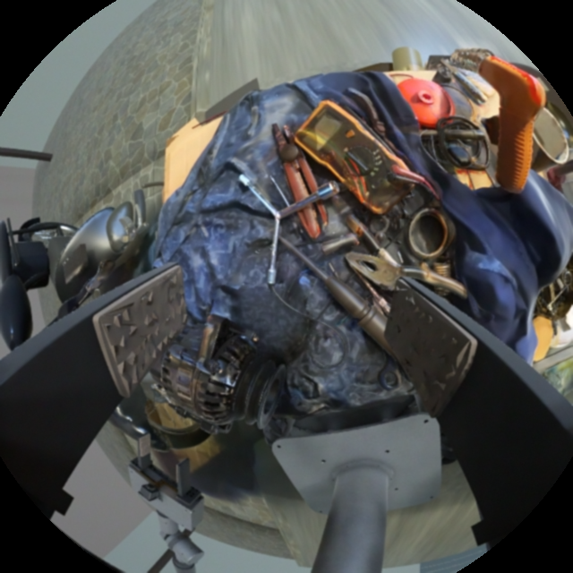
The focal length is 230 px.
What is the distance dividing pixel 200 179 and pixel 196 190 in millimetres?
19

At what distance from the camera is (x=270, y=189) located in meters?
0.301

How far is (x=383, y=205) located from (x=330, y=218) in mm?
73

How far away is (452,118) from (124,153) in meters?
1.791

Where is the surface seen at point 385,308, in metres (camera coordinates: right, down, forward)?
(0.124, 0.027, 0.268)

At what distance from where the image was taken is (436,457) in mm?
422

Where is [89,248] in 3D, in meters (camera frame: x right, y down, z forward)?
(-0.750, -0.145, 0.636)

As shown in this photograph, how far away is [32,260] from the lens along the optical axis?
69.6 cm

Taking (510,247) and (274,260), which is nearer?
(510,247)

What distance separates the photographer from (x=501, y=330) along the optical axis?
18.2 centimetres

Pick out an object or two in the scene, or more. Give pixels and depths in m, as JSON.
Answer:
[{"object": "alternator", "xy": [200, 354], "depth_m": 0.234}, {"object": "orange multimeter", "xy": [346, 149], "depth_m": 0.230}, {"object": "red handled pliers", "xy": [295, 180], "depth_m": 0.277}, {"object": "grey motorcycle", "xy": [89, 259], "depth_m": 0.646}, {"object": "beige pliers", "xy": [381, 275], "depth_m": 0.252}]

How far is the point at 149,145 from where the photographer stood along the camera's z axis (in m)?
1.039

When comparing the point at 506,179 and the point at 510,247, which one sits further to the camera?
the point at 510,247

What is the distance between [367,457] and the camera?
0.486m

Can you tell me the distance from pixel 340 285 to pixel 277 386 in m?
0.162

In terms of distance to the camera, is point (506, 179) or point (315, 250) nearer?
point (506, 179)

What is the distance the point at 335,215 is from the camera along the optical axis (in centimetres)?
28.0

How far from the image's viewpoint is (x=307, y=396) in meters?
0.321
